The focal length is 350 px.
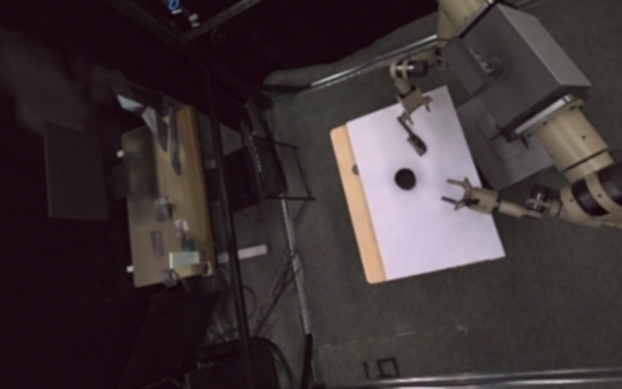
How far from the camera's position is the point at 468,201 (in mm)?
1278

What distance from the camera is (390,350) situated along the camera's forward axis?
7.046ft

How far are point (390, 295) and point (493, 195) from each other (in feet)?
3.72

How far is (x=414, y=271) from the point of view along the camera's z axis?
5.094 ft

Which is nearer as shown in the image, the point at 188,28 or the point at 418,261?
the point at 418,261

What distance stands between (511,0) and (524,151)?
3.486 feet

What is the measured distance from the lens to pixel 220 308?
264.1cm

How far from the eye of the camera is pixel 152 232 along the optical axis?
199.8 centimetres

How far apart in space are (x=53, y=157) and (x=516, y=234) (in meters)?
2.58

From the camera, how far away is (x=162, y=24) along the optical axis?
5.411 feet

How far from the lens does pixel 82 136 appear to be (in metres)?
2.03

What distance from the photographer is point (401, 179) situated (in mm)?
1621

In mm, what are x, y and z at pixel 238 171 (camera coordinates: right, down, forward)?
(-467, -147, 2230)

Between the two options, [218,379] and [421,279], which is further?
[421,279]

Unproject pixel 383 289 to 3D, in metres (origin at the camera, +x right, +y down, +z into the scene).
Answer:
(0.462, 0.604, 2.207)

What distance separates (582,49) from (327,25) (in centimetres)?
145.9

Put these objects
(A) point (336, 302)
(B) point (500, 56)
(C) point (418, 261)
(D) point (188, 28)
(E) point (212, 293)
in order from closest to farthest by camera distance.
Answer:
(B) point (500, 56), (C) point (418, 261), (D) point (188, 28), (A) point (336, 302), (E) point (212, 293)
